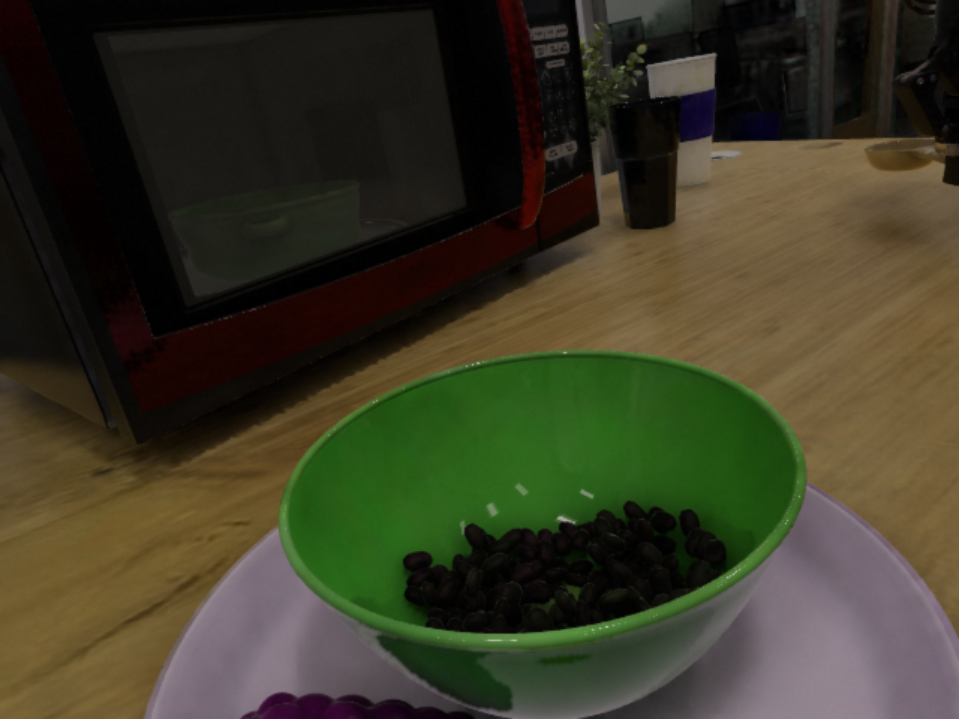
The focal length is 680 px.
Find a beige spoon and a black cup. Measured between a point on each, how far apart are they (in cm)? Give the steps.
Beige spoon: at (880, 159), depth: about 67.9 cm
Black cup: at (657, 125), depth: about 69.6 cm
Offset in the image plane: about 22.2 cm
Depth offset = 69.6 - 67.9 = 1.7 cm
Distance = sqrt(offset in the image plane^2 + depth offset^2) = sqrt(22.2^2 + 1.7^2) = 22.3 cm
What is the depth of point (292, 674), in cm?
24.2
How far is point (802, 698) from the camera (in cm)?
20.3
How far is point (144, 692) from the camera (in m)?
0.25
